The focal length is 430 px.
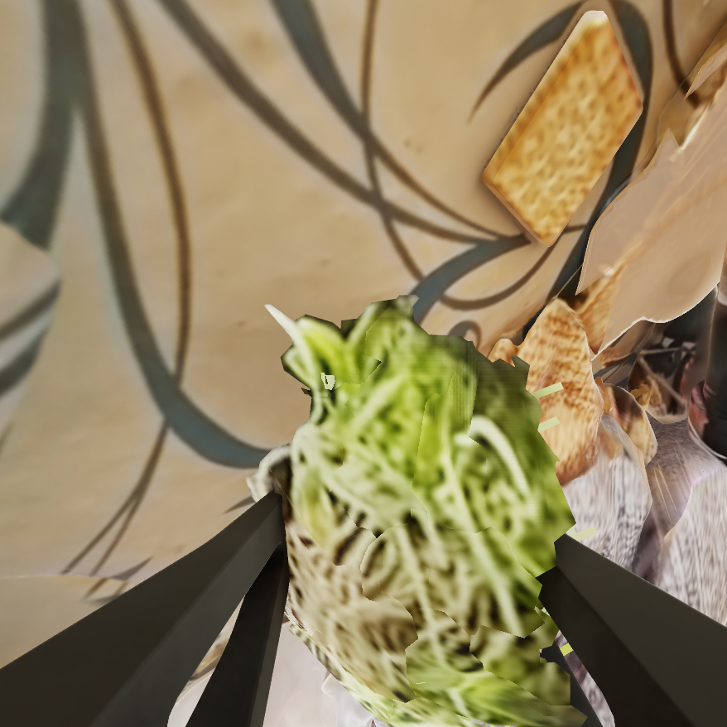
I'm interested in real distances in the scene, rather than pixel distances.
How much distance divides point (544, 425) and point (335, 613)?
5.9 cm

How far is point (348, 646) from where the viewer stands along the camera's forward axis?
3.46 inches

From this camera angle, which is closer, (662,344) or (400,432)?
(400,432)

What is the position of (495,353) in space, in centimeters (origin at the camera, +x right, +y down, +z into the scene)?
(7.0, -0.5, 22.4)

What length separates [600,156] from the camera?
0.171m

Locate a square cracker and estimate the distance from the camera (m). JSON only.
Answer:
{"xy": [562, 161], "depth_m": 0.162}

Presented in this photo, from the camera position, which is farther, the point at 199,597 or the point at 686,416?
the point at 686,416

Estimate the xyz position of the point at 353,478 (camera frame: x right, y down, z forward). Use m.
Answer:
(-0.002, 0.023, 0.084)

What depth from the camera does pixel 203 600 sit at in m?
0.062

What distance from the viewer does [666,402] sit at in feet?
0.991

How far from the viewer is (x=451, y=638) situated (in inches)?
2.76

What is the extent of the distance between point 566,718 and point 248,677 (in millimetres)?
58

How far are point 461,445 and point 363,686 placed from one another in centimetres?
7.8

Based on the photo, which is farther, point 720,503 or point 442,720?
point 720,503

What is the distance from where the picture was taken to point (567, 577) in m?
0.062

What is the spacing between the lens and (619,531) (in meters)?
0.232

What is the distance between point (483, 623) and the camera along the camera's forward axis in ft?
0.218

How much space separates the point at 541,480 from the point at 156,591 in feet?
0.204
